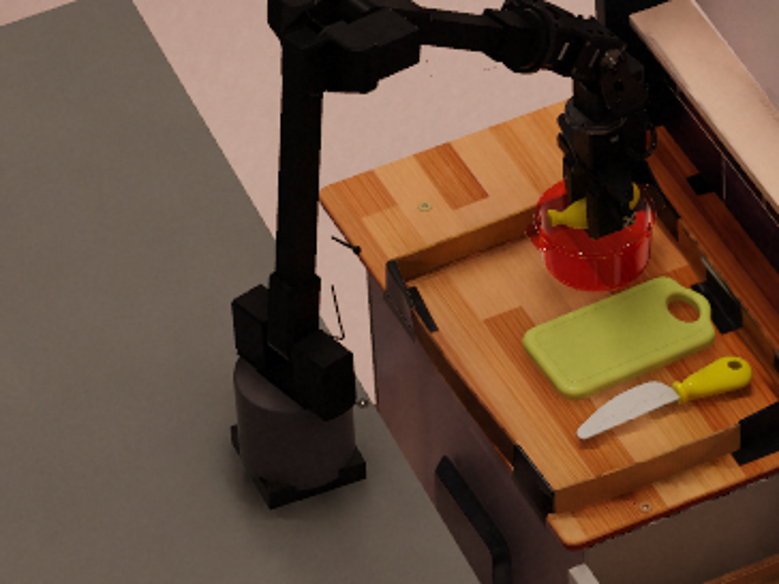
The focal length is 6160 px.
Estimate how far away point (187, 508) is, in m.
4.36
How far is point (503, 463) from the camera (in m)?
4.42
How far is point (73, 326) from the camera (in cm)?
449.3
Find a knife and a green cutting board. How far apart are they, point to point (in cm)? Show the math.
Knife: at (606, 418), depth ≈ 442.6 cm
Green cutting board: at (608, 360), depth ≈ 446.8 cm
Gap across the image ≈ 4.1 cm
Depth gap = 446.8 - 442.6 = 4.2 cm
Straight-line distance = √(gap across the image² + depth gap²) = √(4.1² + 4.2²) = 5.9 cm
